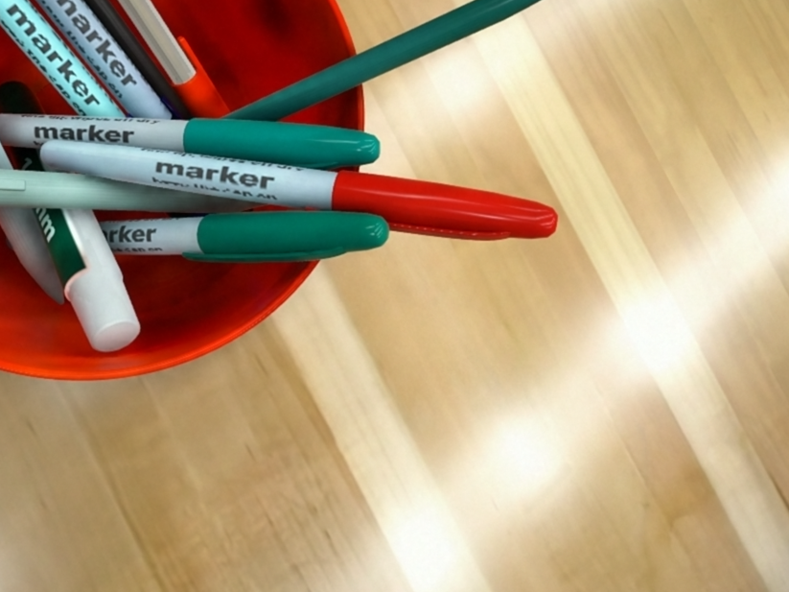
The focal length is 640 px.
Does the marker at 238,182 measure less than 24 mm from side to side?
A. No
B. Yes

B. Yes

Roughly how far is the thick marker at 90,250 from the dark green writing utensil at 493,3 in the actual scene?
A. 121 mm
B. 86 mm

A. 121 mm

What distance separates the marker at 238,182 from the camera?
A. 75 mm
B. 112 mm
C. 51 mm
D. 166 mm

D. 166 mm

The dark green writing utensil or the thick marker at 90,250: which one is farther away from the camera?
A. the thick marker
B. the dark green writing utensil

A. the thick marker

